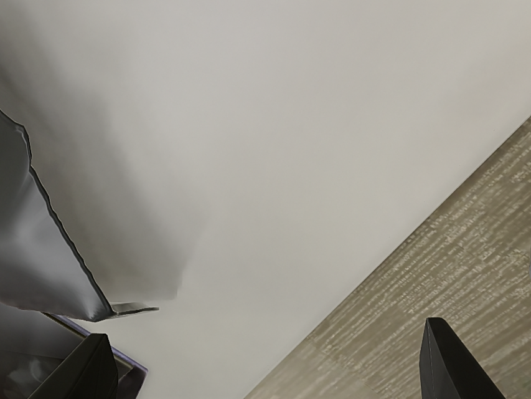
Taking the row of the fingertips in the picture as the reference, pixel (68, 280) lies above it.
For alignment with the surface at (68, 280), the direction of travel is left.
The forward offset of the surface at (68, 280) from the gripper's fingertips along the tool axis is 12.1 cm.
